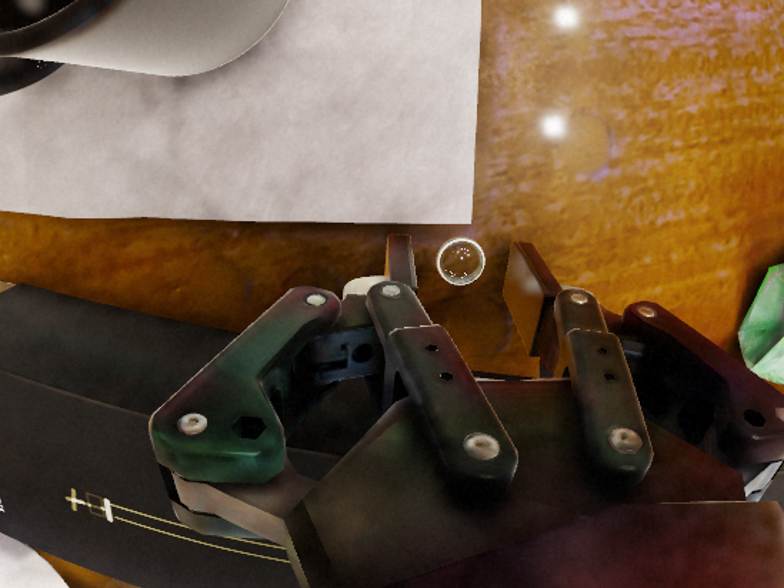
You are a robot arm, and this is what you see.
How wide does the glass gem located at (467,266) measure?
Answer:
17 millimeters
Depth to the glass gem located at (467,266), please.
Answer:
176 millimeters
